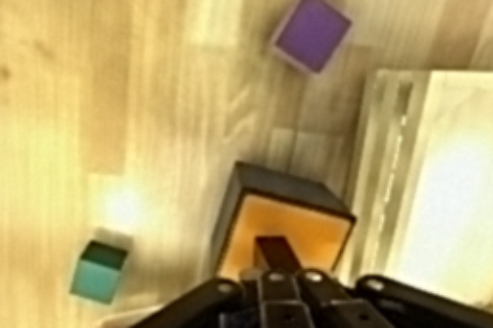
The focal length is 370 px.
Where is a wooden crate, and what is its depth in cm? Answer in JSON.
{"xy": [447, 185], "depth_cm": 21.3}
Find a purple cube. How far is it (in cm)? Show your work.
Position in the image: (311, 31)
Edges: (284, 17), (335, 51)
Size in pixels = √((335 - 284)² + (51 - 17)²) = 61 px
Physical size ≈ 2.8 cm
Depth = focal length × physical size / size in pixels = 370 × 2.8 / 61 = 17.0 cm
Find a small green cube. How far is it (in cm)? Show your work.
Position in the image: (94, 261)
Edges: (90, 299), (107, 243)
Size in pixels = √((107 - 90)² + (299 - 243)²) = 59 px
Physical size ≈ 3.4 cm
Depth = focal length × physical size / size in pixels = 370 × 3.4 / 59 = 21.3 cm
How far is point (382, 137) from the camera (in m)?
0.176
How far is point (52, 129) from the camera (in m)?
0.208
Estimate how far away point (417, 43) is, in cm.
19.0
